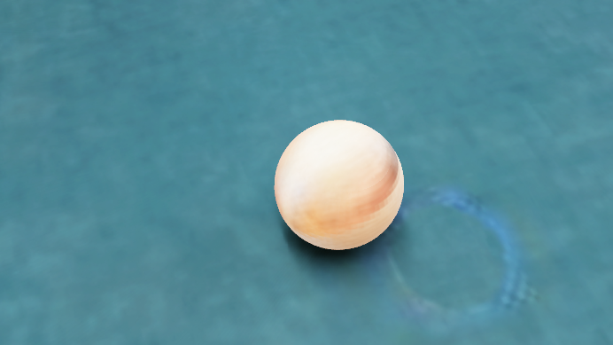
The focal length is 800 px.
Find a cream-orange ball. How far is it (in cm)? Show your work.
Pixel: (314, 186)
Edge pixels: (274, 185), (403, 185)
Size in pixels = 403 − 274 = 129 px
Real size ≈ 6.2 cm
Distance = focal length × real size ÷ size in pixels = 800 × 6.2 ÷ 129 = 38.4 cm
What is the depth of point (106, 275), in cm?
41.8
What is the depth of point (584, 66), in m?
0.483
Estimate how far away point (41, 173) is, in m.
0.458
